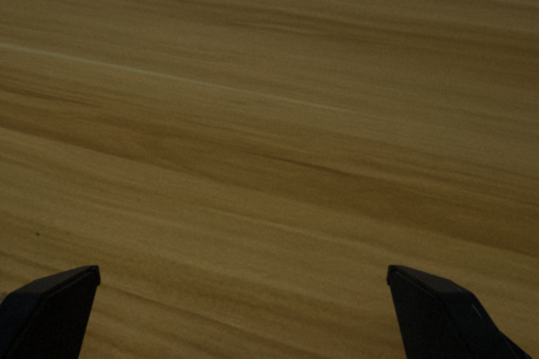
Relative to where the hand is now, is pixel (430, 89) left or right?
right

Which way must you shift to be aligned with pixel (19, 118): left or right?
left

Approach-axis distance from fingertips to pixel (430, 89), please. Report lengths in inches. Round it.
9 inches

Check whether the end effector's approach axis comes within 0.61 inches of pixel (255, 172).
no

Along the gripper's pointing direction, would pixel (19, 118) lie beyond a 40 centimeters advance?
no

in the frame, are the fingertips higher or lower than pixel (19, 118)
lower

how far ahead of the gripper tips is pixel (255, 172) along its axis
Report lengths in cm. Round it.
15 centimeters

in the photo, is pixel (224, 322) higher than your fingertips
no

